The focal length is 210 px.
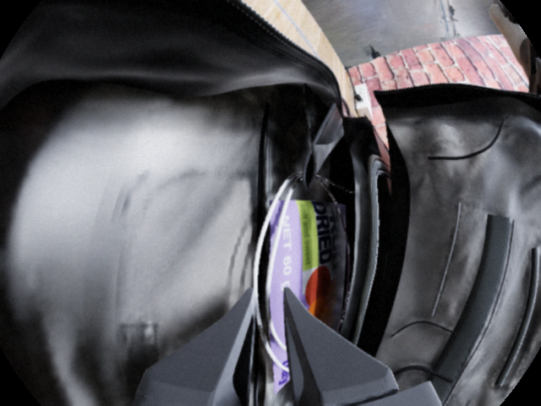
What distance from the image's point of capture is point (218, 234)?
4.88 inches

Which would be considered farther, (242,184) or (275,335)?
(242,184)

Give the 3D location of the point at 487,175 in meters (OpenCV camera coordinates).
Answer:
(0.126, -0.016, 0.075)

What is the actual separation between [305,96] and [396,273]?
0.14 meters

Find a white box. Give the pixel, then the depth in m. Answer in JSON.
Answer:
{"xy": [360, 91], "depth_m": 0.651}

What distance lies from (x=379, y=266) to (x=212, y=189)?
0.28 metres

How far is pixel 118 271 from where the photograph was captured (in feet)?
0.25

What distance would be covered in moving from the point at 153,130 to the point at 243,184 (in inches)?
2.68

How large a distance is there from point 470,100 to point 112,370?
0.27 metres

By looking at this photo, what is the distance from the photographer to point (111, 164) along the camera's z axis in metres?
0.08

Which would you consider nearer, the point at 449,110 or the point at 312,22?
the point at 449,110

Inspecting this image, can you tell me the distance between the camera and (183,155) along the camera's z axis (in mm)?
108

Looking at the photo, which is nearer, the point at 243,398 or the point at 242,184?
the point at 243,398

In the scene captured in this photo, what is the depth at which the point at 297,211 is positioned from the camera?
14.5 centimetres

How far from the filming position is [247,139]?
14.4cm

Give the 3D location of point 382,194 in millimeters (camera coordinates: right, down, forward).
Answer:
(176, -13, 300)

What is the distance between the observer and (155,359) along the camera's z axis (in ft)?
0.27

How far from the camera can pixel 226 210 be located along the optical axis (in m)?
0.13
